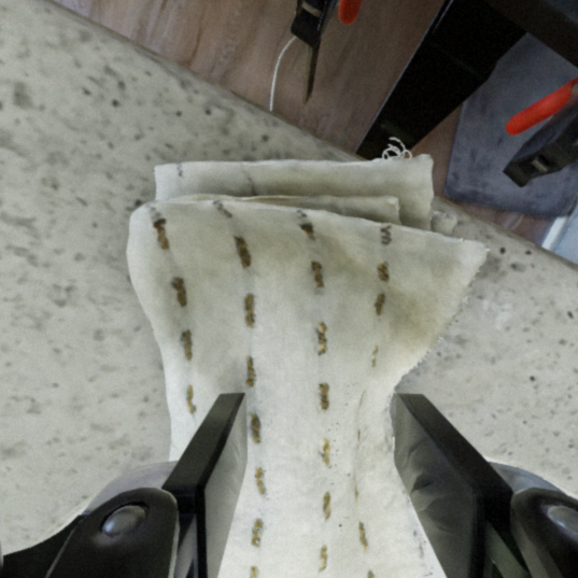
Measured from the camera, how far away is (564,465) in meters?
0.137

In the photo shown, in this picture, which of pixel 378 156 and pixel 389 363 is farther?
pixel 378 156

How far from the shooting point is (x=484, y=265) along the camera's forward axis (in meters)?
0.127

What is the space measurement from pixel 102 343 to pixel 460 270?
0.139 metres

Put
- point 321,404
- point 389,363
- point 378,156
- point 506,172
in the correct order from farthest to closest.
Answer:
point 378,156 → point 506,172 → point 389,363 → point 321,404

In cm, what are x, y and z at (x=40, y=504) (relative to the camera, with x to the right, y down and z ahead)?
(-11.6, 10.1, 13.9)

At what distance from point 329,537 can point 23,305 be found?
0.493ft

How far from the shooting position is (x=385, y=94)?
922 millimetres

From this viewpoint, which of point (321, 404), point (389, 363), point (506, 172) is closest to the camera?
point (321, 404)

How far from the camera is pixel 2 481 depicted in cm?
13.8

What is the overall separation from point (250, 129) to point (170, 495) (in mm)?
123

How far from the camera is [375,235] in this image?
2.78 inches

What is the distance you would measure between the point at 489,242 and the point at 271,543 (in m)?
0.141

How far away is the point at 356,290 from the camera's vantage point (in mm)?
87

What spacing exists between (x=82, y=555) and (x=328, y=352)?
0.066 meters

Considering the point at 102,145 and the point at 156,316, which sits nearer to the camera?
the point at 156,316

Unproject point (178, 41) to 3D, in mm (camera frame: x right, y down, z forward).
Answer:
(-323, -724, 911)

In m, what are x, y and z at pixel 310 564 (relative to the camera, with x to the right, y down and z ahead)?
(0.007, 0.090, 0.092)

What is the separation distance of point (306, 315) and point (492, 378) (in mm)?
105

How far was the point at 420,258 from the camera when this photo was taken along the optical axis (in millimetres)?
75

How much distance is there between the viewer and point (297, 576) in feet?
0.308

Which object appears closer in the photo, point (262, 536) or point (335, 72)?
point (262, 536)

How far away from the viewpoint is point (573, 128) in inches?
7.85
